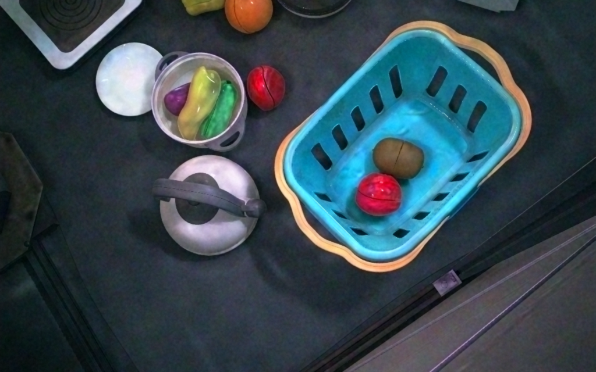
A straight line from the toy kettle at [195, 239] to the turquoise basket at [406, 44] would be 33.6 centimeters long.
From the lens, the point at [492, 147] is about 82.8 centimeters away.
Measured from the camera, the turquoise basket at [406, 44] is 83.0 centimeters away.
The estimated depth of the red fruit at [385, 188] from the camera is 86.9 centimeters.
